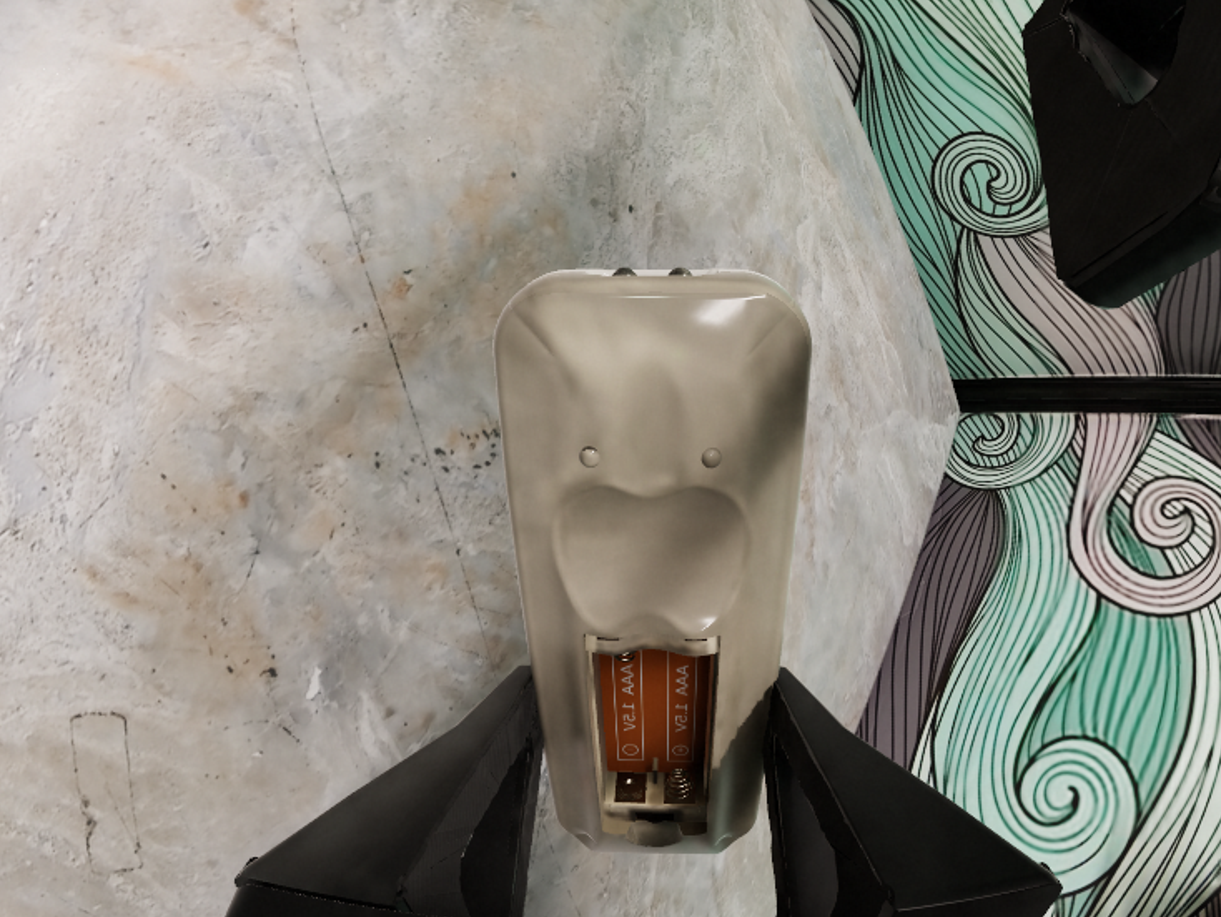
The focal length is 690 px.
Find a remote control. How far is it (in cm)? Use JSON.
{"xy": [676, 443], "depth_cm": 10.0}
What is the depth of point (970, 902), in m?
0.06
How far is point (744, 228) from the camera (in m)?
0.39
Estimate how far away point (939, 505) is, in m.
0.69
